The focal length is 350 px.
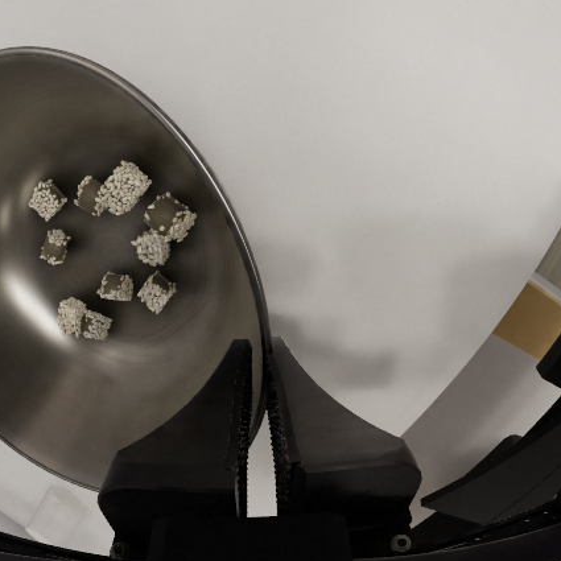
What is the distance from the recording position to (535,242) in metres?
0.164

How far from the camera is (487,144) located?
150mm

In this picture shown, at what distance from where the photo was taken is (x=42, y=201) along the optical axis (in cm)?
16.7

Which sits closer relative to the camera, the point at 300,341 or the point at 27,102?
the point at 27,102

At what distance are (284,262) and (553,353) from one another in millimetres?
156

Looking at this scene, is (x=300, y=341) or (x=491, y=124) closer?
(x=491, y=124)

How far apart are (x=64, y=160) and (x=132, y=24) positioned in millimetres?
87

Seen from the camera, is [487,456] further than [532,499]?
Yes

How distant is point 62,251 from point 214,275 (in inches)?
3.81

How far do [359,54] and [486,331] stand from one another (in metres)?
0.168

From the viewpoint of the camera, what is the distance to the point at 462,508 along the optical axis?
21.1 cm

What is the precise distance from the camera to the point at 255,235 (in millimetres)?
188

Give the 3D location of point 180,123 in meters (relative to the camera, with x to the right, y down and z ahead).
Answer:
(-0.051, -0.083, 0.168)

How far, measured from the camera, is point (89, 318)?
0.199 meters

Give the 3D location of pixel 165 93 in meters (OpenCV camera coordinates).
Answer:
(-0.058, -0.100, 0.162)

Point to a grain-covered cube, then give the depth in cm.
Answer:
(124, 288), 19.0 cm

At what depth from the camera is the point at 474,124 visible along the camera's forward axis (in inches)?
5.82

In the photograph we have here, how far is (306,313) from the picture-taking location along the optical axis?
202 millimetres
